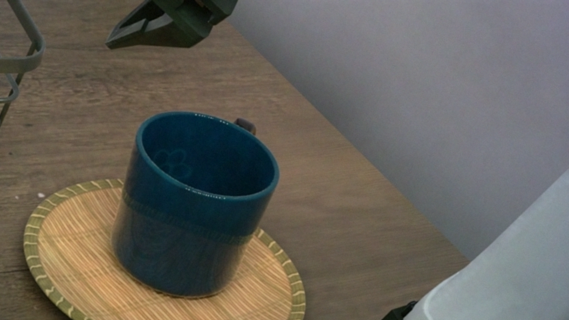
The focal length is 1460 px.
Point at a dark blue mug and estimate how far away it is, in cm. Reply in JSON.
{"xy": [206, 201], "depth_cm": 84.9}
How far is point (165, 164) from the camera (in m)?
0.933
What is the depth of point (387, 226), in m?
1.051
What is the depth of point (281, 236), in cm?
100.3
